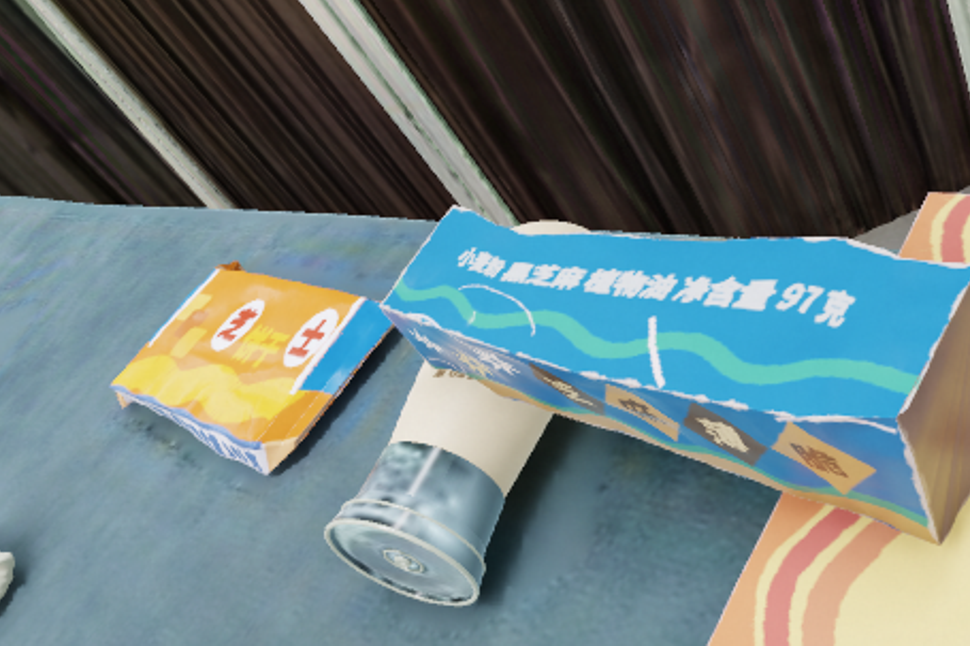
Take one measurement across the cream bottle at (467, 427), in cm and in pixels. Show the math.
Actual size ~ 5.0 cm
Opposite edges: (407, 400), (528, 454)
Size in the image = sqrt((528 - 407)**2 + (454 - 400)**2) = 133 px
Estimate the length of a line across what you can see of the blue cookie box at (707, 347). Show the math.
Actual size ~ 6.7 cm
Opposite edges: (672, 451), (744, 239)
Size in the image = sqrt((744 - 672)**2 + (451 - 239)**2) = 224 px
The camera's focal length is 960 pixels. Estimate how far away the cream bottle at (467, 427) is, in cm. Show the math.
Distance = focal length * actual size / size in the image = 960 * 5.0 / 133 = 36.1 cm
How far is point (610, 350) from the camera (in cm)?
27.0
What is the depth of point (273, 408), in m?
0.449
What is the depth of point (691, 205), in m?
1.004
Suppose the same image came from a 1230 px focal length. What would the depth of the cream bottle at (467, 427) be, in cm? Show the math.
Distance = focal length * actual size / size in the image = 1230 * 5.0 / 133 = 46.2 cm
